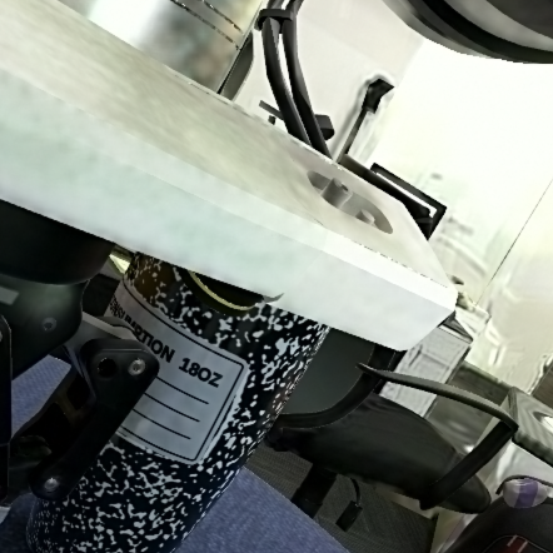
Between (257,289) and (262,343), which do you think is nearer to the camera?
(257,289)

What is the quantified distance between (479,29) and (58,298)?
136mm

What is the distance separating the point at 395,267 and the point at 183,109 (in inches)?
2.19

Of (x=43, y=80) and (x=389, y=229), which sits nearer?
(x=43, y=80)

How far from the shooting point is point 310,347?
13.28 inches

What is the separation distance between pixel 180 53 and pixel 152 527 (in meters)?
0.212

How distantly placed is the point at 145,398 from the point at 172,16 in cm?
17.0

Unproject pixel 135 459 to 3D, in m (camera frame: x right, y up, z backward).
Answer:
(-0.056, -0.073, -0.327)

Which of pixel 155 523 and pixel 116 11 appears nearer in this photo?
pixel 116 11

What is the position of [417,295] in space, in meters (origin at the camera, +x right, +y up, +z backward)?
(0.032, -0.004, -0.184)

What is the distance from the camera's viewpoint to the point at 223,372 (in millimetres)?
319

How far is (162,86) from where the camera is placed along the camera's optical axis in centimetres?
15.9

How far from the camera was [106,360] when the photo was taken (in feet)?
0.853

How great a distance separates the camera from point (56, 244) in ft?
0.677

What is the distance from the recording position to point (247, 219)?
0.152 meters

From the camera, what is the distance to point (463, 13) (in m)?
0.191

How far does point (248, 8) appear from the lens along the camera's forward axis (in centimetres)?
21.2
